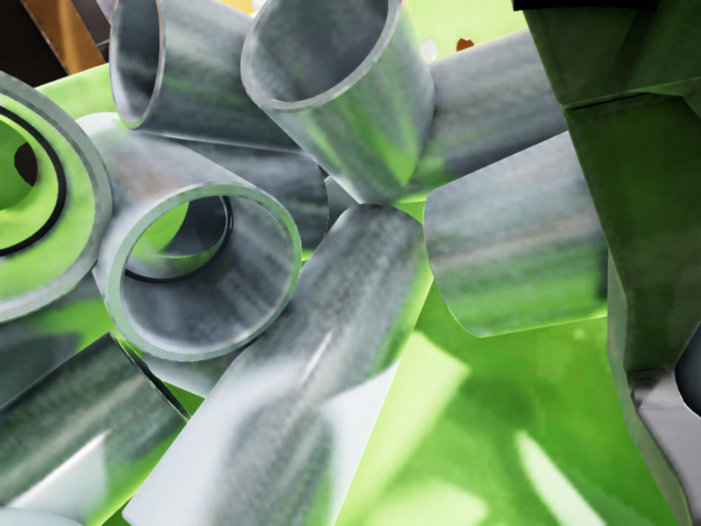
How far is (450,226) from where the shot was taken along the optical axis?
7.7 cm

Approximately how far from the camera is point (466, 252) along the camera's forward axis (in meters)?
0.074

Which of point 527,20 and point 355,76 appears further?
point 355,76

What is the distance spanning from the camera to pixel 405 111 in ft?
0.276

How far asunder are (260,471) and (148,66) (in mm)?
115

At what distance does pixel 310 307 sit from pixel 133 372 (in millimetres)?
45

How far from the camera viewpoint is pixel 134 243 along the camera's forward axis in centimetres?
6.1

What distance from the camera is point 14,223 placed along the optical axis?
97mm

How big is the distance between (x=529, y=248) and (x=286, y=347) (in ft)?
0.172

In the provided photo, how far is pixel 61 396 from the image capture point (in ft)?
0.281

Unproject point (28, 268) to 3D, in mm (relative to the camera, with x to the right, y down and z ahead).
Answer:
(-60, 1, 71)

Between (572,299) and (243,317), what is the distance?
0.223 feet

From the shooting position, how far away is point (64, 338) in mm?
97

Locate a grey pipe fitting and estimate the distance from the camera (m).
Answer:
(195, 266), 0.105 m

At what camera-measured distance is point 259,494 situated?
0.212 feet

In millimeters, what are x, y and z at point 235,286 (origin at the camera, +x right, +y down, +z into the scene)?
(-29, 6, 96)

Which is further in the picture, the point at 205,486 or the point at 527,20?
the point at 205,486

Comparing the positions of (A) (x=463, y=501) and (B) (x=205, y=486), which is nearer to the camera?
(B) (x=205, y=486)
